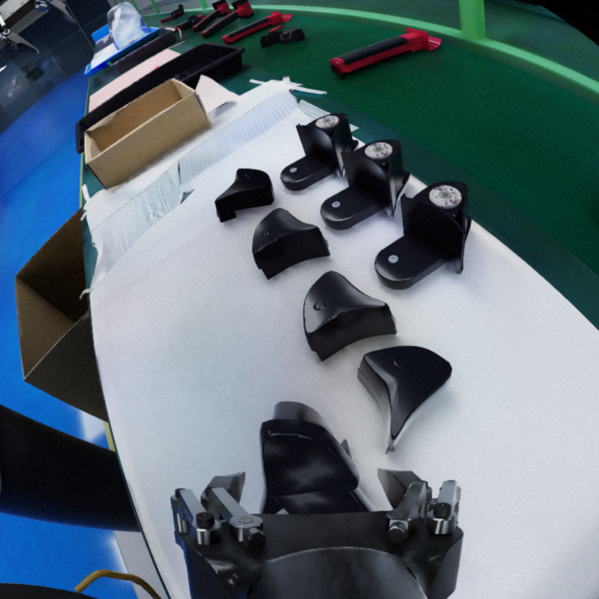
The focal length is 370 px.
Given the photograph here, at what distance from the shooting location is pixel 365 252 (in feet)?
1.103

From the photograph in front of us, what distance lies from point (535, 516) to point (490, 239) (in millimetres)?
238

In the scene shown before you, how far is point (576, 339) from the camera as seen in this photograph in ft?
0.759

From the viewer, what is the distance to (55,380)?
2.154 feet

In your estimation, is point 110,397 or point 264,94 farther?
point 264,94

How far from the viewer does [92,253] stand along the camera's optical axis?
49.1cm

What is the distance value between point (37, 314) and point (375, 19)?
1195mm

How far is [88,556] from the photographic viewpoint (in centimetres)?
93.2

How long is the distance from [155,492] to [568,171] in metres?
0.557

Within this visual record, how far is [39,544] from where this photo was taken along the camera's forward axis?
3.248 ft

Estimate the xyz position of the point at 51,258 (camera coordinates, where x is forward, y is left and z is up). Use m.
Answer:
(0.894, 0.719, 0.125)

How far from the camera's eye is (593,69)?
17.98 inches

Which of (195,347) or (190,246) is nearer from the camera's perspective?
(195,347)

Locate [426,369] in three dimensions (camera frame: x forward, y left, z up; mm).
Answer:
(228, -83, -46)

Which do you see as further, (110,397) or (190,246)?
(190,246)

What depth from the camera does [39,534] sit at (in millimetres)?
1015

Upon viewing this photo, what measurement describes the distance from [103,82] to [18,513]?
5.727 feet
